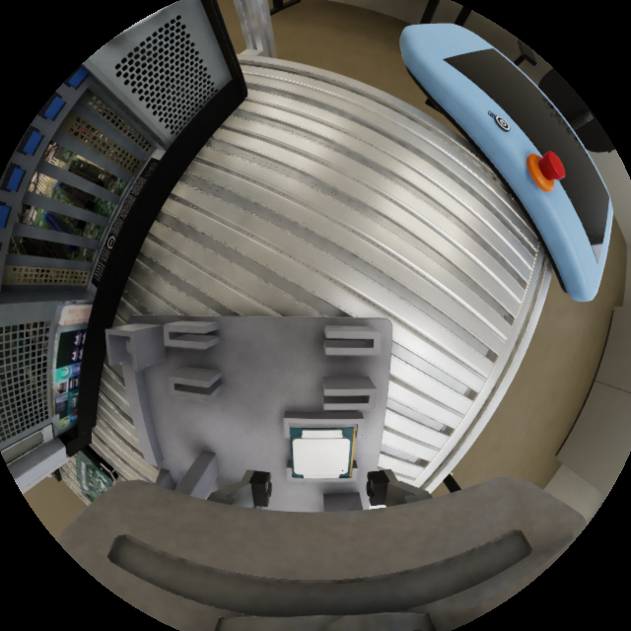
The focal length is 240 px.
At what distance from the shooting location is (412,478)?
0.183m

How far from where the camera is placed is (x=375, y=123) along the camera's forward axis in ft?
0.513

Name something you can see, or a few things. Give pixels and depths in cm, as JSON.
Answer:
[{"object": "silver cpu", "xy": [315, 459], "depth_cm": 15.9}, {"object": "robot teach pendant", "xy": [493, 122], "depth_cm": 11.2}]

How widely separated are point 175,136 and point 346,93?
0.522 feet

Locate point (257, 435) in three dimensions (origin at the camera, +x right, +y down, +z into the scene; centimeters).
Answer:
(-4.7, 9.7, 17.1)

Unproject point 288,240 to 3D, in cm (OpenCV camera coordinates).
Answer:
(-2.0, -5.5, 16.5)

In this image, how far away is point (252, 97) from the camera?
15.3 centimetres

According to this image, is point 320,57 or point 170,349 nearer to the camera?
point 170,349

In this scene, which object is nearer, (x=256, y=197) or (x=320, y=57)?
(x=256, y=197)

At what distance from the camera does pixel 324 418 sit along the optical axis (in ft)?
0.524

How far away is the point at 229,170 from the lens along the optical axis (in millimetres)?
161

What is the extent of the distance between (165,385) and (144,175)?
179 mm

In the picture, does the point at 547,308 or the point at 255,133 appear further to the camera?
the point at 547,308

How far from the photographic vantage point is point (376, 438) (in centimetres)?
17.1

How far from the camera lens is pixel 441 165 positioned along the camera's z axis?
161mm

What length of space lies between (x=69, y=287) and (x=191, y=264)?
0.116 meters

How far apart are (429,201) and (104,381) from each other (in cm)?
36.5

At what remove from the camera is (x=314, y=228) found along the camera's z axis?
164 mm
